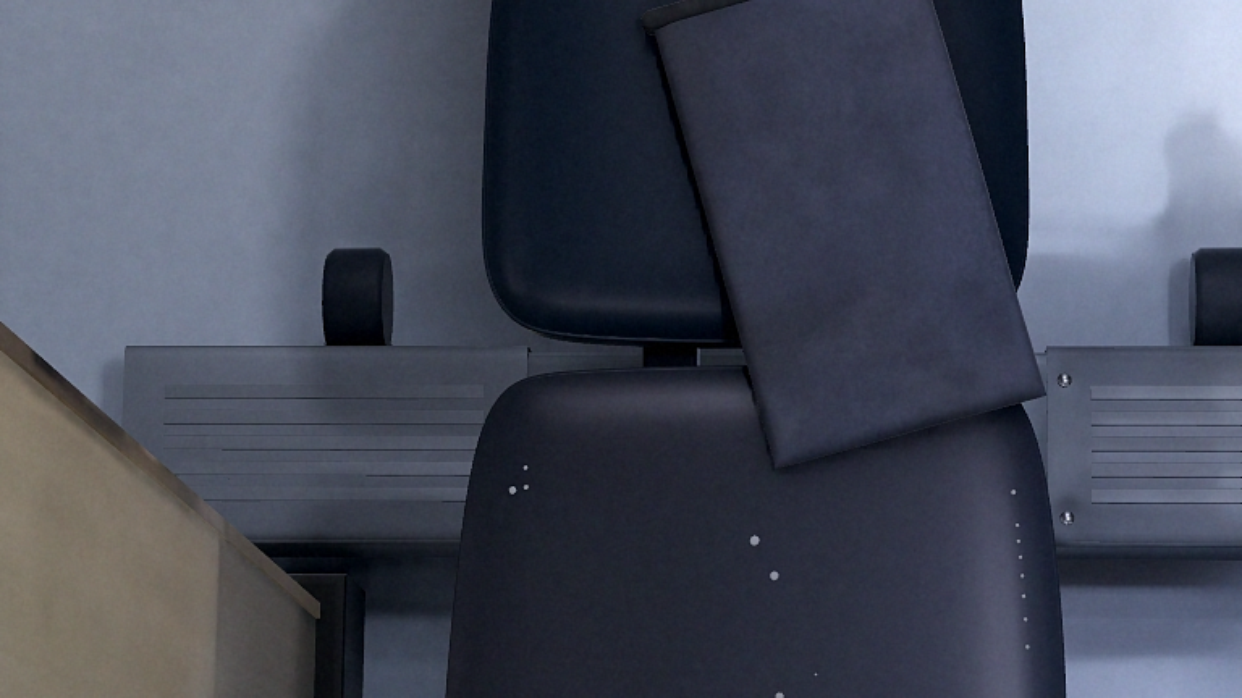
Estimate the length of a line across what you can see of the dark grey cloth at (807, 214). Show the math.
Physical span ≈ 11.5 cm
Endpoints: (713, 242), (979, 164)
Span in pixels = sqrt((979 - 713)^2 + (242 - 164)^2) = 277 px
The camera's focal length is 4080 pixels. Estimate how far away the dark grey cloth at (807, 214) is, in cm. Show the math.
Depth = focal length * physical span / span in pixels = 4080 * 11.5 / 277 = 169.4 cm
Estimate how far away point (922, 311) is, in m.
1.686
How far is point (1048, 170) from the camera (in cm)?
216.1
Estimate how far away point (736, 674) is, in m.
1.674
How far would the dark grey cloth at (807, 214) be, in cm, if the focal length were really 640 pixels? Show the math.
Depth = focal length * physical span / span in pixels = 640 * 11.5 / 277 = 26.6 cm
